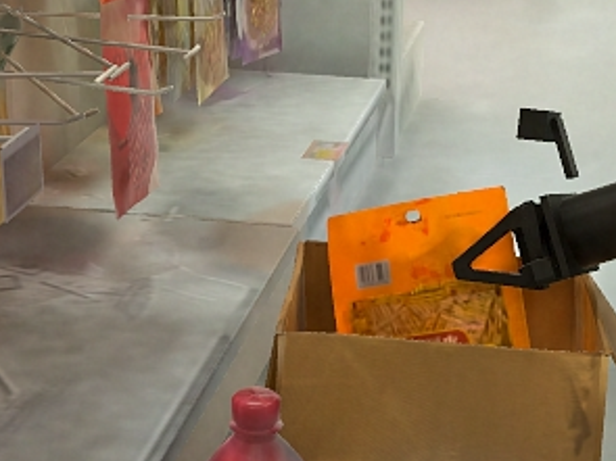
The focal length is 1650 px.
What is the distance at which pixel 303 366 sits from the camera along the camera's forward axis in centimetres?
122.3

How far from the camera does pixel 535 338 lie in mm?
1419

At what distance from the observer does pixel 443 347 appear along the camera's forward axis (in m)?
1.21

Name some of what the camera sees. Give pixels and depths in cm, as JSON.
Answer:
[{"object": "pale yellow packet", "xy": [218, 74], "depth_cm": 217.3}]

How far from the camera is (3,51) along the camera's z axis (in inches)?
60.85

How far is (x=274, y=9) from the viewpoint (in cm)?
237.8

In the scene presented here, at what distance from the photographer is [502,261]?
1303mm
